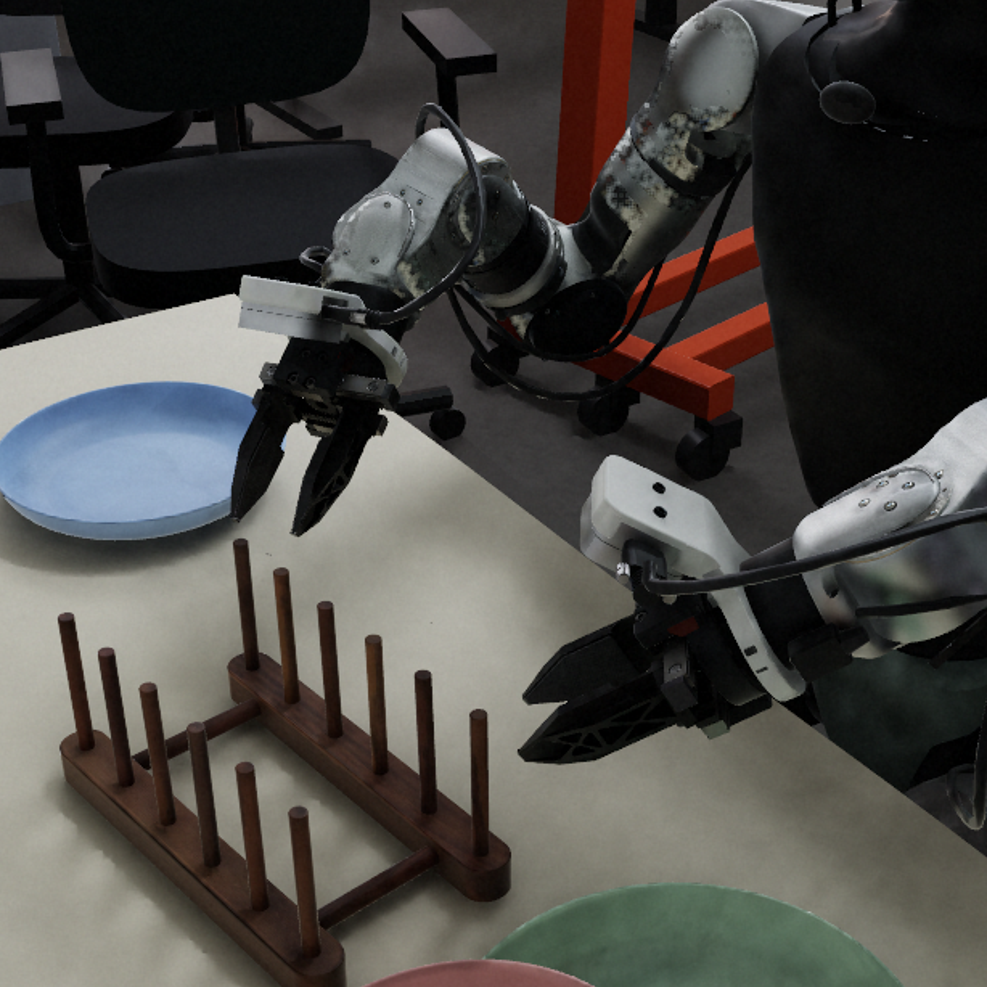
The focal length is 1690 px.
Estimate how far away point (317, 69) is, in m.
2.565
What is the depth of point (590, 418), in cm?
275.2
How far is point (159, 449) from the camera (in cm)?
114.4
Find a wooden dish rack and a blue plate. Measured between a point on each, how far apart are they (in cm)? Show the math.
Wooden dish rack: pixel (245, 909), depth ≈ 74.5 cm
Blue plate: pixel (145, 478), depth ≈ 111.0 cm
Offset in the image plane ≈ 21.9 cm
Depth offset = 111.0 − 74.5 = 36.5 cm
Total distance = √(offset in the image plane² + depth offset²) = √(21.9² + 36.5²) = 42.6 cm
